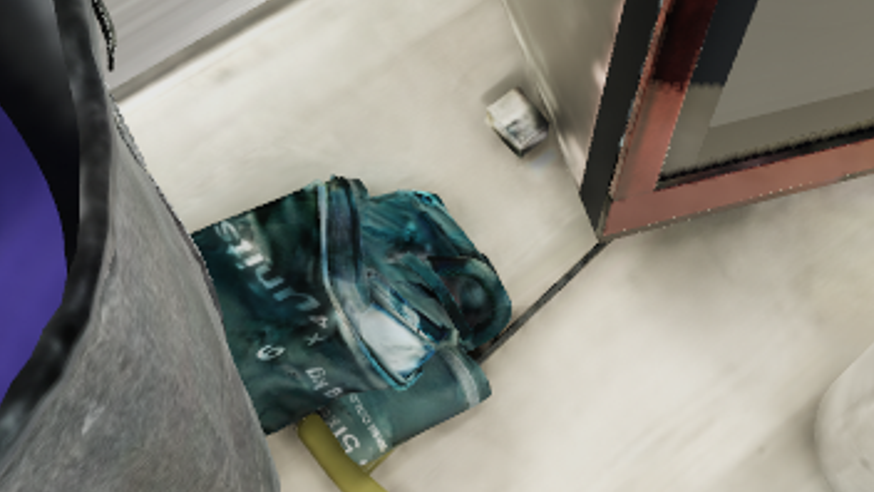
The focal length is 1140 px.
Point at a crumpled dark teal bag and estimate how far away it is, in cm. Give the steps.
Pixel: (331, 344)
Endpoints: (310, 184), (416, 437)
Size in the image = √((416 − 310)² + (437 − 184)²) = 274 px
True size ≈ 14.0 cm
Distance = focal length × true size / size in the image = 1140 × 14.0 / 274 = 58.2 cm
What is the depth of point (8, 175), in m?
0.464
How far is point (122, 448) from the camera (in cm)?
33.4
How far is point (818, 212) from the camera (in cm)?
65.0
